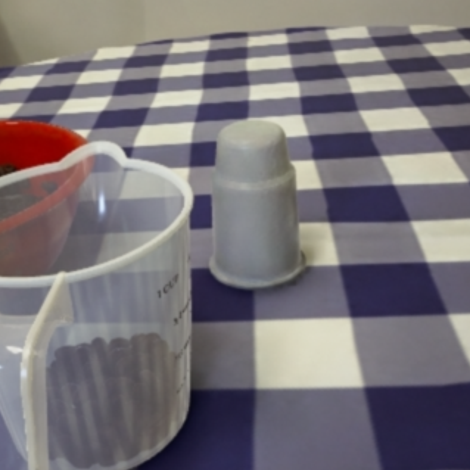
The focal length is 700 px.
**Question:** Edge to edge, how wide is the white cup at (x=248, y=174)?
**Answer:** around 3.8 centimeters

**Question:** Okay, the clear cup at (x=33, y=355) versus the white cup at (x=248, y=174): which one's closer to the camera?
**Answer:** the clear cup

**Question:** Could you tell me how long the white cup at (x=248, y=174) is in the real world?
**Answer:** around 7.7 centimeters

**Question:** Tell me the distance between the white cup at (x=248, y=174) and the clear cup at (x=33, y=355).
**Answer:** around 16.4 centimeters

